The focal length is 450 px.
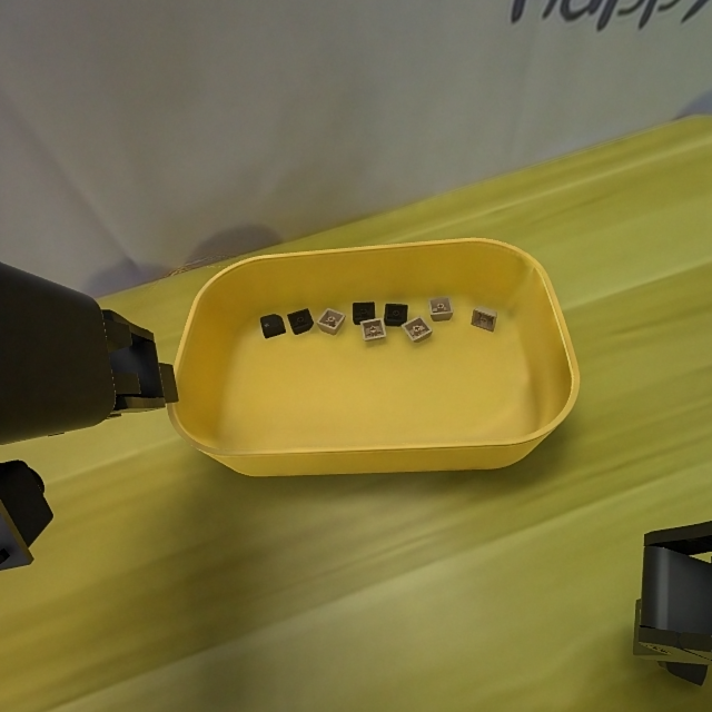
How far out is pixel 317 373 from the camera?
0.339m

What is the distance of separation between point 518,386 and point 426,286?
10.3 cm

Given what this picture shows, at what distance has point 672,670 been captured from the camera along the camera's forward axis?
0.685ft

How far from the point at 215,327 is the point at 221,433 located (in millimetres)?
78

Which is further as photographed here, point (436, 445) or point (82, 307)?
point (436, 445)

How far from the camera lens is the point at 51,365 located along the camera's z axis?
10.5cm

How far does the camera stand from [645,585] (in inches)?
5.51

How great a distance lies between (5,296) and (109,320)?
46 millimetres

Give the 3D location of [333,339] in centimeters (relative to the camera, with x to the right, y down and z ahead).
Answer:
(-1.8, -1.3, 35.5)

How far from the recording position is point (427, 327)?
33.9cm

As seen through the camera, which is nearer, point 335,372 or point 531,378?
point 531,378

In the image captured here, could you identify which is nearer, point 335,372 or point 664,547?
point 664,547

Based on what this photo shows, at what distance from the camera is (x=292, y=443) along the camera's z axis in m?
0.309

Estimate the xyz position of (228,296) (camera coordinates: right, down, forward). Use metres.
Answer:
(-0.097, -0.045, 0.342)

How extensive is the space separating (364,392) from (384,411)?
0.84 inches

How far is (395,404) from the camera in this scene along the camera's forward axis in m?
0.316

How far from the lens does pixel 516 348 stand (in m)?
0.326
